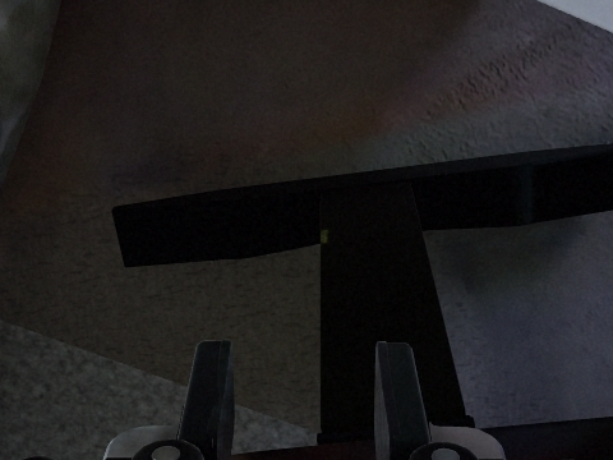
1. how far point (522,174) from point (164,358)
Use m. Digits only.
0.56
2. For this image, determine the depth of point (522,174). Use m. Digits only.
1.10
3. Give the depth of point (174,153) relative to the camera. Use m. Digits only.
1.24
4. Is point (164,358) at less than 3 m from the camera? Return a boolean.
true
